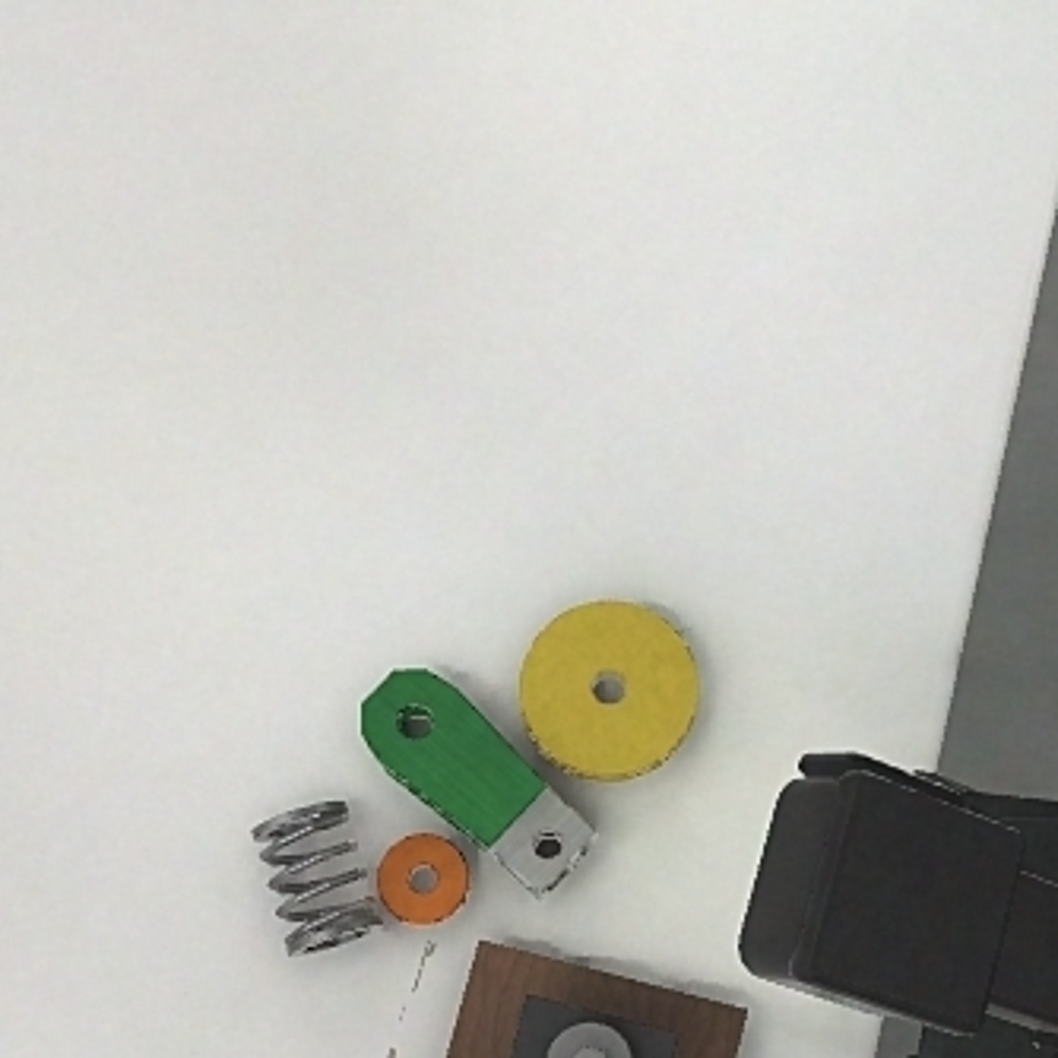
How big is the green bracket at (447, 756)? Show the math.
Actual span ≈ 8.2 cm
Opposite edges: (377, 686), (566, 875)
Span in pixels = √((566 − 377)² + (875 − 686)²) = 267 px
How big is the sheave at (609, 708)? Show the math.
Actual span ≈ 5.8 cm
Opposite edges: (609, 599), (609, 782)
Span in pixels = 782 − 599 = 183 px
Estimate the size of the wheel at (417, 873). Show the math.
Actual span ≈ 2.8 cm
Opposite edges: (390, 846), (455, 911)
Span in pixels = √((455 − 390)² + (911 − 846)²) = 92 px
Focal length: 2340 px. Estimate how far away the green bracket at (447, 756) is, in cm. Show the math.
Distance from the camera = focal length × actual span ÷ span in pixels = 2340 × 8.2 ÷ 267 = 71.9 cm
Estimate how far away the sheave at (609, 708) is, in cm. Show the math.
Distance from the camera = focal length × actual span ÷ span in pixels = 2340 × 5.8 ÷ 183 = 74.2 cm
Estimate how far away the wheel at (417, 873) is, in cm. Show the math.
Distance from the camera = focal length × actual span ÷ span in pixels = 2340 × 2.8 ÷ 92 = 71.2 cm
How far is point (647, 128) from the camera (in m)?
0.791
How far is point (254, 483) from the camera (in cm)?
75.0
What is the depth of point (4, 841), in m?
0.717
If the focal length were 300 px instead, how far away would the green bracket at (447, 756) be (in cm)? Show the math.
Distance from the camera = focal length × actual span ÷ span in pixels = 300 × 8.2 ÷ 267 = 9.2 cm
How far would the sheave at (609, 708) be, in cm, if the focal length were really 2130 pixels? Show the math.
Distance from the camera = focal length × actual span ÷ span in pixels = 2130 × 5.8 ÷ 183 = 67.5 cm
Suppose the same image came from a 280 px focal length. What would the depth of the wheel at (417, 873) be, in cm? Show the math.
Distance from the camera = focal length × actual span ÷ span in pixels = 280 × 2.8 ÷ 92 = 8.5 cm
